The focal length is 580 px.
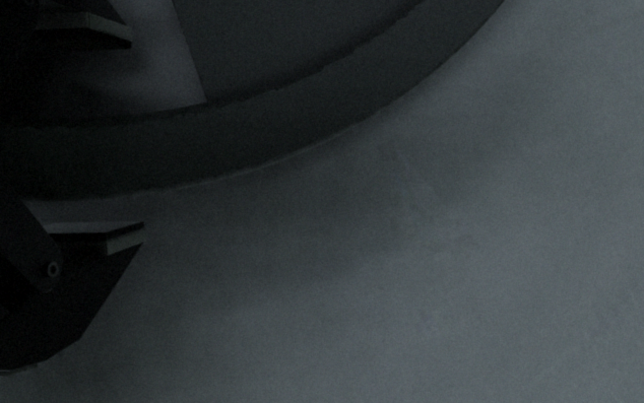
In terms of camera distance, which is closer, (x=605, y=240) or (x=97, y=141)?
(x=97, y=141)

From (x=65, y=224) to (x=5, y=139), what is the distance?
3.2 cm

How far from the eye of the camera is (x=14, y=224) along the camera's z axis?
0.360ft

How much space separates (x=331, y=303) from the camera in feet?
0.62

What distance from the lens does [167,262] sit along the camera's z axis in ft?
0.59

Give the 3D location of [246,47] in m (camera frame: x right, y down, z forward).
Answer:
(-0.018, -0.037, 0.142)

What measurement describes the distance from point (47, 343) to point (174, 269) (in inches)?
2.41

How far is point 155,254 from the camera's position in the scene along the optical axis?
17.8 cm

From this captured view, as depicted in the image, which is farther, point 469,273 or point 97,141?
point 469,273

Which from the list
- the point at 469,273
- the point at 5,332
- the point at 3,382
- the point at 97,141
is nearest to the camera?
the point at 5,332

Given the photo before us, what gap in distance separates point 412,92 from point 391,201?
37 millimetres

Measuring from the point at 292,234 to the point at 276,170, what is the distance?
21 mm

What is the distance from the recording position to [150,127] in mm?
136

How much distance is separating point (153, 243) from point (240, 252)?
0.083 feet

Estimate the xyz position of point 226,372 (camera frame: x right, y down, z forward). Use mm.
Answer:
(-29, 53, 185)

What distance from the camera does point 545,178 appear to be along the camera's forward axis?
20.0cm

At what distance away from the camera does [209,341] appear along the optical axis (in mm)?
183

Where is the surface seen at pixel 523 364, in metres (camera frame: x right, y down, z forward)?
(0.074, 0.060, 0.206)

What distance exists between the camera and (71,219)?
173mm

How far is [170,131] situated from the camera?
137 mm

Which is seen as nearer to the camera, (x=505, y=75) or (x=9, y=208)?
(x=9, y=208)

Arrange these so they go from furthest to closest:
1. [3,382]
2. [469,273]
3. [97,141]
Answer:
1. [469,273]
2. [3,382]
3. [97,141]

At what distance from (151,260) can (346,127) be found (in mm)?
75
